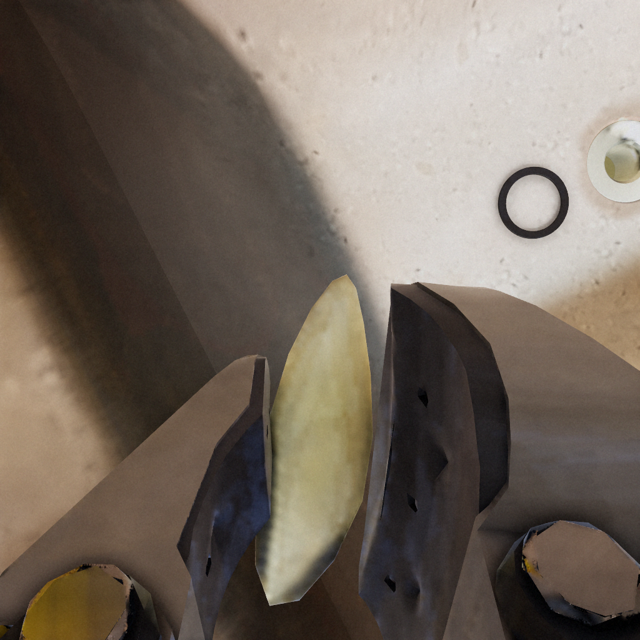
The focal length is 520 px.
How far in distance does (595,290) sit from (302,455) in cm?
34.6

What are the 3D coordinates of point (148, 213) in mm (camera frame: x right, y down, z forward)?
(-51, -31, 152)

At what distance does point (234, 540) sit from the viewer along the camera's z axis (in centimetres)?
6.9

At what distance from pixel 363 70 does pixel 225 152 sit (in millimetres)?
129

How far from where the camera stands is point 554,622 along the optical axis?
3.3cm

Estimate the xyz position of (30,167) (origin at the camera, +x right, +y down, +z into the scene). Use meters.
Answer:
(-0.063, -0.033, 0.111)

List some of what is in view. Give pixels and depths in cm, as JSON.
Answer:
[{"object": "black washer", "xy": [507, 219], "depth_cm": 35.9}]

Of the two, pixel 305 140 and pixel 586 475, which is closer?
pixel 586 475

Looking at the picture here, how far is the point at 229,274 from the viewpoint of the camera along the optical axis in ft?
0.622

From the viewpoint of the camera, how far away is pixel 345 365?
0.285 feet

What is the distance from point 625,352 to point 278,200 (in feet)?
0.872

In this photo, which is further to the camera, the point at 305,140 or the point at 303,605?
the point at 305,140

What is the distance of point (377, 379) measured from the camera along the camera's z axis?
1.020 feet

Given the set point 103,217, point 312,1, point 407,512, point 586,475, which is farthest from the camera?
point 312,1

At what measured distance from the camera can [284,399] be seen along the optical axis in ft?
0.284

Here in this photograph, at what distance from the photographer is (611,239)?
36.5 centimetres

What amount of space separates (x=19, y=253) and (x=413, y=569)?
0.301 ft

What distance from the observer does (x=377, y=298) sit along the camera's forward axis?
1.108 ft
